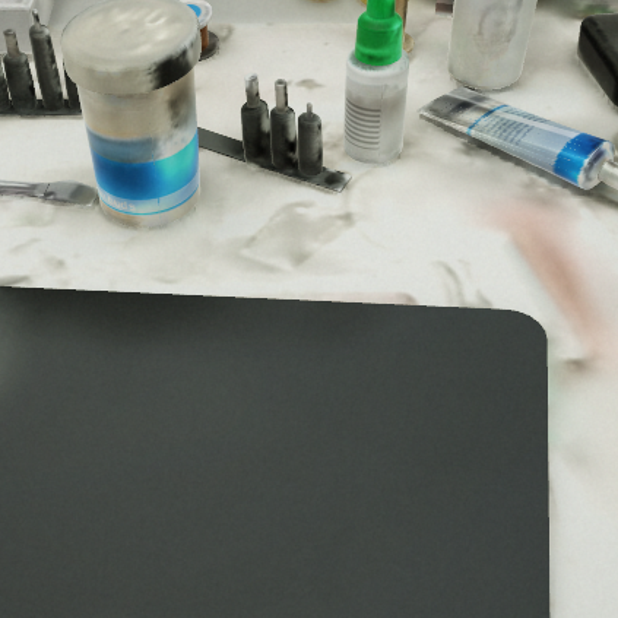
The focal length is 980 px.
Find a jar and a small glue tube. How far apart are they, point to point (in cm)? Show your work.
Jar: at (157, 171), depth ≈ 39.2 cm
Small glue tube: at (577, 159), depth ≈ 41.6 cm
Gap across the image ≈ 17.5 cm
Depth gap = 41.6 - 39.2 = 2.4 cm
Straight-line distance = sqrt(gap across the image^2 + depth gap^2) = sqrt(17.5^2 + 2.4^2) = 17.7 cm
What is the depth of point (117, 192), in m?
0.399
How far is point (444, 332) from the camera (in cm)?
36.4
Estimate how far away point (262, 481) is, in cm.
31.7
